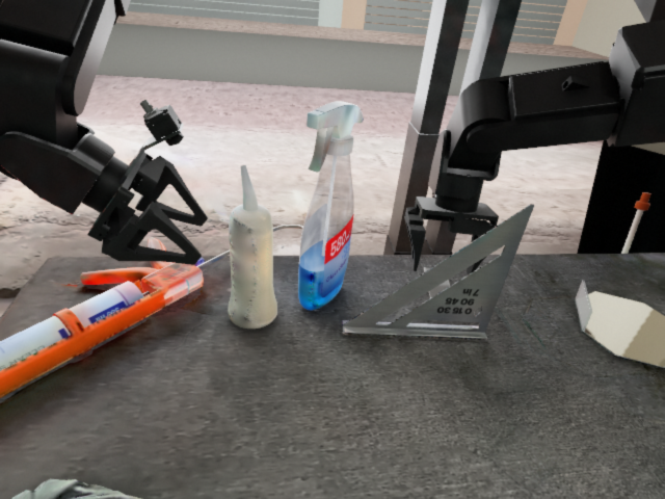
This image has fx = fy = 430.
- Distance from camera to the spot at pixel (557, 381): does it exceed 110 centimeters?
- No.
- The spray bottle at (337, 198) and the orange caulk gun at (108, 318): distance in cm?
- 28.9 centimeters.
- How much distance separates the camera from the orange caulk gun at (108, 318) in cm?
- 47.6 centimeters.
- Estimate the camera's range to the spray bottle at (337, 198). I need it in cm.
- 50.1 centimeters.
- Tell me the distance from the viewpoint to the grey set square at (477, 292). I need it in cm.
- 52.4 centimeters.
- Depth reading at the spot at pixel (253, 408) in cm?
- 44.6 centimeters.
- Nearer to camera: the spot at pixel (382, 282), or the spot at pixel (606, 482)?
- The spot at pixel (606, 482).
- How far does the cream squeeze bottle at (255, 239) lie from the point of view of this shot in cm?
- 47.0 centimeters.
